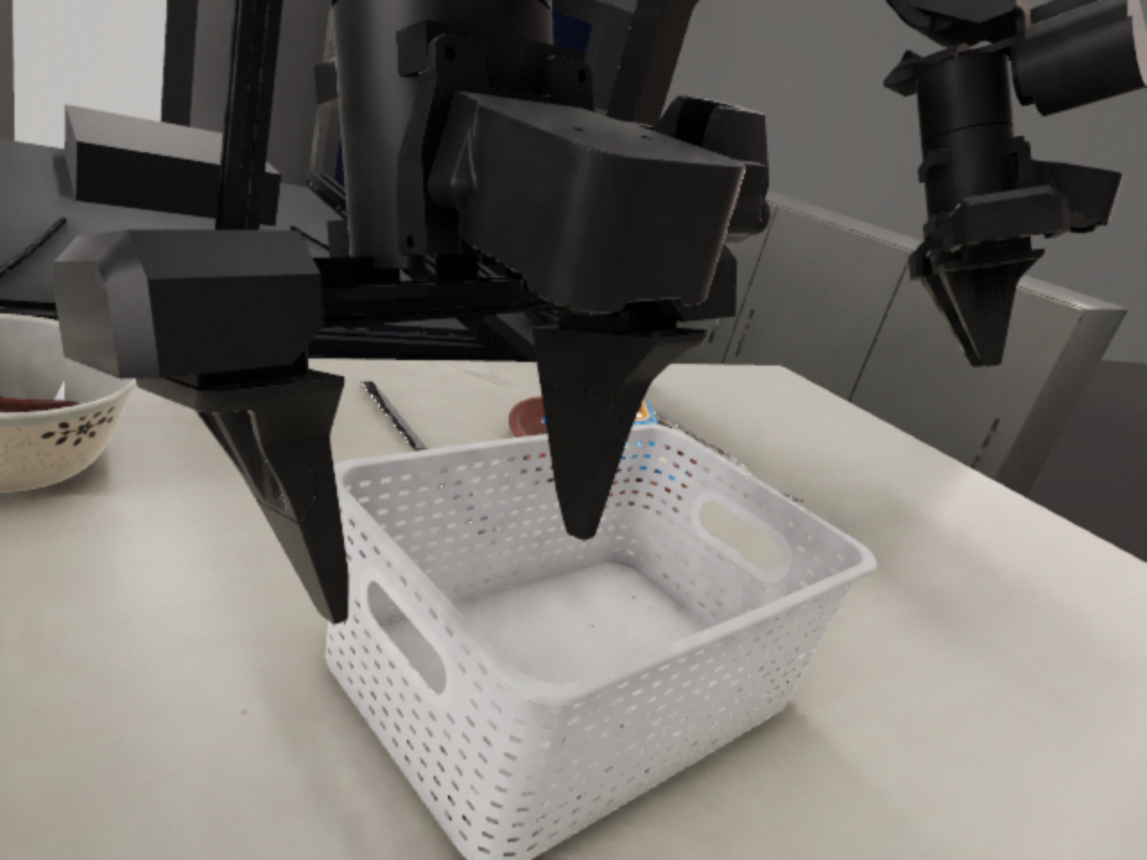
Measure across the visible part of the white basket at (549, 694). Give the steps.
Physical span ≈ 16.6 cm
Edges: (498, 439), (691, 763)
Span in pixels = sqrt((691 - 498)^2 + (763 - 439)^2) = 377 px
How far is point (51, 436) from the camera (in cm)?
37.5
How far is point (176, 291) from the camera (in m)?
0.150
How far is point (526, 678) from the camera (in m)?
0.237
